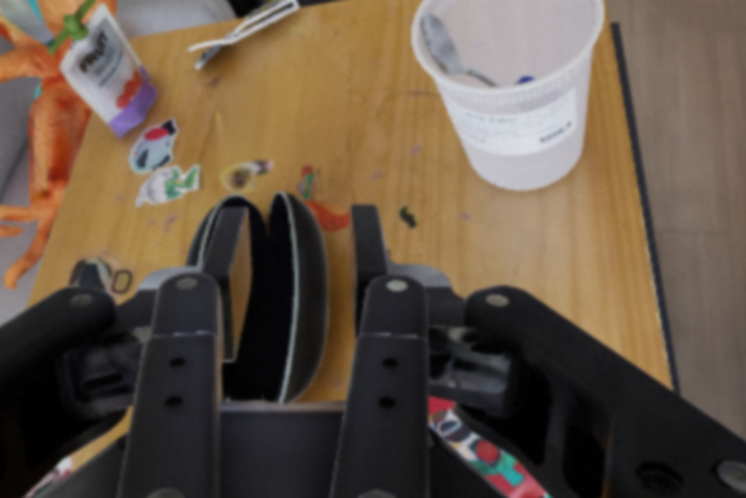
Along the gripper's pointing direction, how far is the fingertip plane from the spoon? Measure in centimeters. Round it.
31 centimeters
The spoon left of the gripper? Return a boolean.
false
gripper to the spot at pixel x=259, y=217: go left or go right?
left
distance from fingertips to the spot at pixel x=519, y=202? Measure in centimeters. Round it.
37 centimeters
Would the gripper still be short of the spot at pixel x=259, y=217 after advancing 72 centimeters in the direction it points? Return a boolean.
false
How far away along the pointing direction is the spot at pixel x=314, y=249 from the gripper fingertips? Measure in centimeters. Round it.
27 centimeters
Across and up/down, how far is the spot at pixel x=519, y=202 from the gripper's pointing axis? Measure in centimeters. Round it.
right 15 centimeters; down 13 centimeters
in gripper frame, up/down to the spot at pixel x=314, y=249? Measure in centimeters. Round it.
down 15 centimeters
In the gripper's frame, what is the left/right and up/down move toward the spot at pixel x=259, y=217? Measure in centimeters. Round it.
left 5 centimeters; down 16 centimeters
